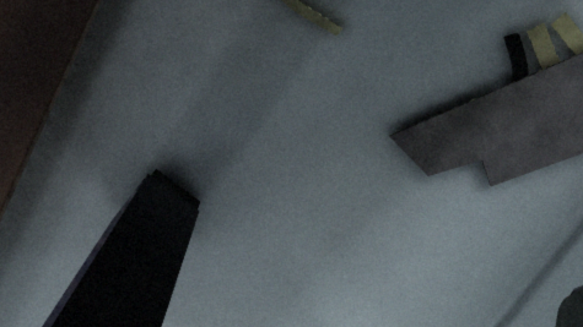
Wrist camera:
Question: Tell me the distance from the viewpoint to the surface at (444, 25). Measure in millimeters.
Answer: Somewhere near 505 mm.

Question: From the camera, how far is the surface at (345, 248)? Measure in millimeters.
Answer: I'd say 542 mm.

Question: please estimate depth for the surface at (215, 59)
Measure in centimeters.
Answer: Around 50.8 cm.

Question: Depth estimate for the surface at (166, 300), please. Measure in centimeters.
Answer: 37.4 cm.

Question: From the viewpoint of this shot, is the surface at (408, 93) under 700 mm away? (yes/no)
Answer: Yes.

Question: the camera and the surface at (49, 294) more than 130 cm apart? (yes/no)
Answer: No.

